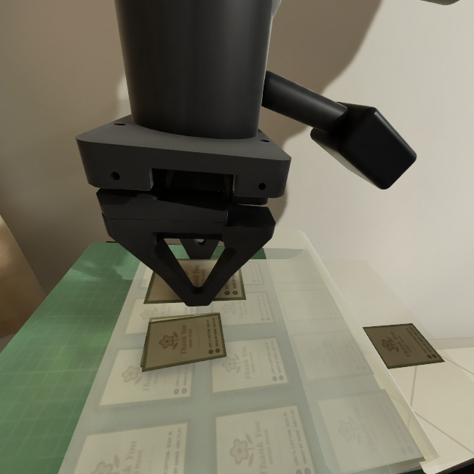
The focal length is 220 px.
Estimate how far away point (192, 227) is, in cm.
8.7
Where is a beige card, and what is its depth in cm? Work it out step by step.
Pixel: (199, 338)
Edge pixels: (144, 347), (223, 334)
Size in pixels = sqrt((223 - 144)^2 + (347 - 334)^2) = 80 px
True size ≈ 6.5 cm
Distance = focal length * true size / size in pixels = 220 * 6.5 / 80 = 17.9 cm
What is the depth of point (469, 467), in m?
0.443
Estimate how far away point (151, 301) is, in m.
0.140
